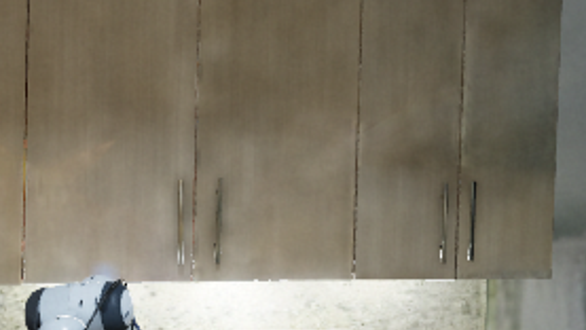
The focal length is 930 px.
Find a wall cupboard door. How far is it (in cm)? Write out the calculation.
Location: (252, 182)
Edges: (197, 76), (357, 80)
Apparent size = √((357 − 197)² + (80 − 76)²) = 160 px
Real size ≈ 40.1 cm
Depth = focal length × real size ÷ apparent size = 930 × 40.1 ÷ 160 = 233.1 cm
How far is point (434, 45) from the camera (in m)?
2.326
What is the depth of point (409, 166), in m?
2.327
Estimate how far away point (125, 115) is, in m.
2.198
